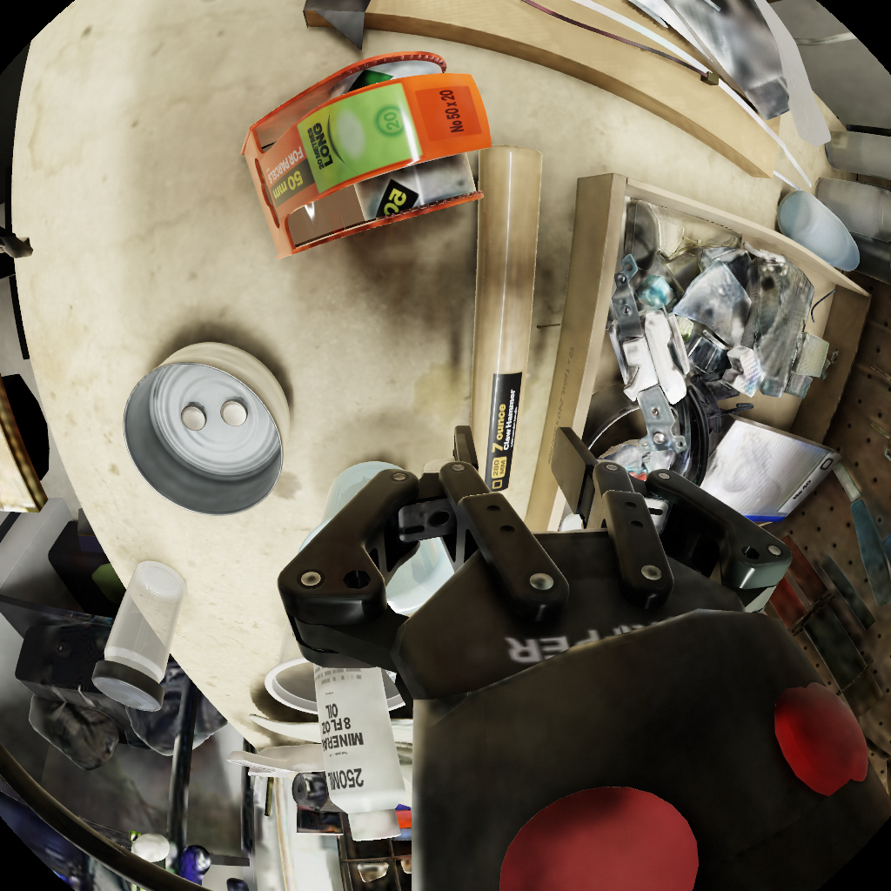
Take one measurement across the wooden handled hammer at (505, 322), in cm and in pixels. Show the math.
True size ≈ 2.7 cm
Endpoints: (474, 321), (530, 323)
Size in the image = sqrt((530 - 474)^2 + (323 - 321)^2) = 56 px
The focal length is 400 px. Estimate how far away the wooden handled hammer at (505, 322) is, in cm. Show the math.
Depth = focal length * true size / size in the image = 400 * 2.7 / 56 = 19.3 cm
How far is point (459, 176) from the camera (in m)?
0.110
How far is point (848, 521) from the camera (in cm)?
22.9
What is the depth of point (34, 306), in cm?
12.8
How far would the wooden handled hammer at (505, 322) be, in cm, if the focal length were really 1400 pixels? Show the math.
Depth = focal length * true size / size in the image = 1400 * 2.7 / 56 = 67.5 cm
